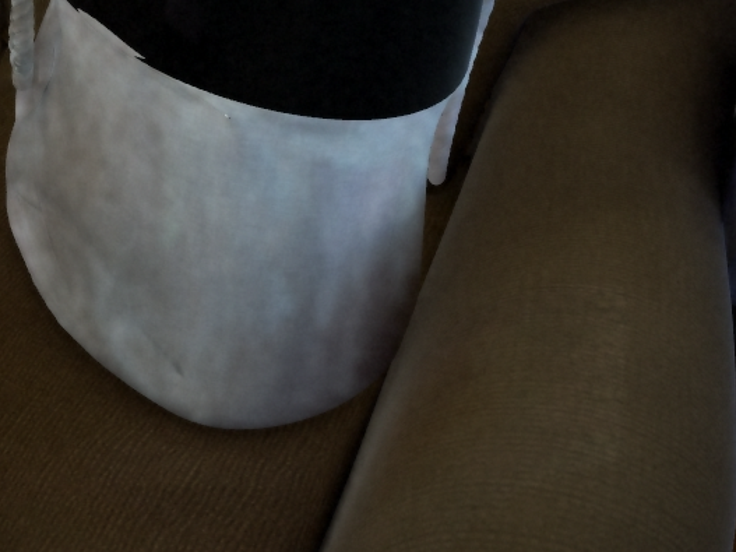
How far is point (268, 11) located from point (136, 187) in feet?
0.62

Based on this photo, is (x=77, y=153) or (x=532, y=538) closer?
(x=532, y=538)

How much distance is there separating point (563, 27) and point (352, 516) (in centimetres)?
52.5

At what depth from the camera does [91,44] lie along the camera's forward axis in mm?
631

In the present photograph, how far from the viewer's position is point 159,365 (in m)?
0.83

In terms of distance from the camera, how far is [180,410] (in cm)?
85.7

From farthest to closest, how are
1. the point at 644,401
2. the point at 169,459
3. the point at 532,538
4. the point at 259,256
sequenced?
the point at 169,459, the point at 259,256, the point at 644,401, the point at 532,538

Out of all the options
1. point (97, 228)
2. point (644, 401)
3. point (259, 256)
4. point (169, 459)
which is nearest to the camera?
point (644, 401)

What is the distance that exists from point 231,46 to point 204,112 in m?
0.05

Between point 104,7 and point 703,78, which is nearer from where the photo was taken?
point 104,7

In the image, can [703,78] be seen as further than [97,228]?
Yes

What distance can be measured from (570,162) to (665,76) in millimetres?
171

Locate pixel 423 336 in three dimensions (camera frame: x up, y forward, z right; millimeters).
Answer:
(-46, 791, 42)

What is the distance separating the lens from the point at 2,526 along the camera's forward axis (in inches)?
29.71

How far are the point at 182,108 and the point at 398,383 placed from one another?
0.958ft

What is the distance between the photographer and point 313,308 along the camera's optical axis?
2.486ft

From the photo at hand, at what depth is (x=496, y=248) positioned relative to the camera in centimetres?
77.1

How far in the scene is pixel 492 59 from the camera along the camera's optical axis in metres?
1.02

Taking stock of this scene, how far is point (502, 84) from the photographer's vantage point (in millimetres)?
1083

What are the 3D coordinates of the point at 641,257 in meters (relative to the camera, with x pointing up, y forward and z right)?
(0.012, 0.716, 0.187)

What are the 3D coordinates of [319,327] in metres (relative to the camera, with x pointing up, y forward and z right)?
(-0.039, 0.780, -0.037)

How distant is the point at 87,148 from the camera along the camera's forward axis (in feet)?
2.35

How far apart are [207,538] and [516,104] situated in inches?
18.47
